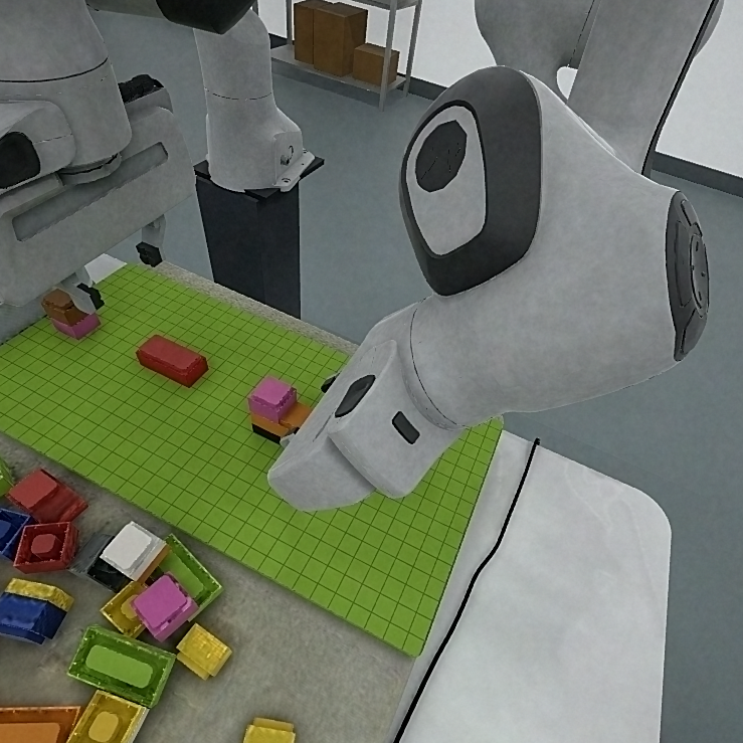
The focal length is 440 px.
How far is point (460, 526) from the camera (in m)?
0.400
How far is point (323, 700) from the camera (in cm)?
31.7
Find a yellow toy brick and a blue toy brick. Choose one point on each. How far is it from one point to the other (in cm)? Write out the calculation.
Yellow toy brick: at (210, 652), depth ≈ 31.3 cm
Blue toy brick: at (3, 526), depth ≈ 34.1 cm
Gap across the image ≈ 18.9 cm
Depth gap = 34.1 - 31.3 = 2.8 cm
Distance = sqrt(gap across the image^2 + depth gap^2) = sqrt(18.9^2 + 2.8^2) = 19.1 cm
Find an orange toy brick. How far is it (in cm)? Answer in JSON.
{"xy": [25, 733], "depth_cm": 27.7}
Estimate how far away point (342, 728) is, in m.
0.308
